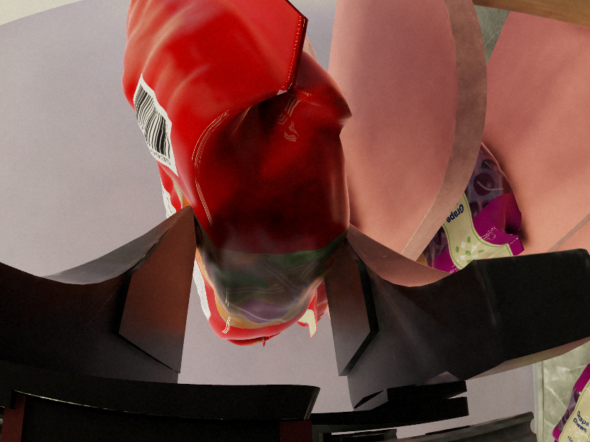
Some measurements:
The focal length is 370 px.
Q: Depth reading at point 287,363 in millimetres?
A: 506 millimetres or so.
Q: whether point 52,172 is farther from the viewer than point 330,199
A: Yes.
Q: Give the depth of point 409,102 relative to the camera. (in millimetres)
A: Depth: 168 millimetres.
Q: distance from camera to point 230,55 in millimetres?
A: 74 millimetres, roughly.
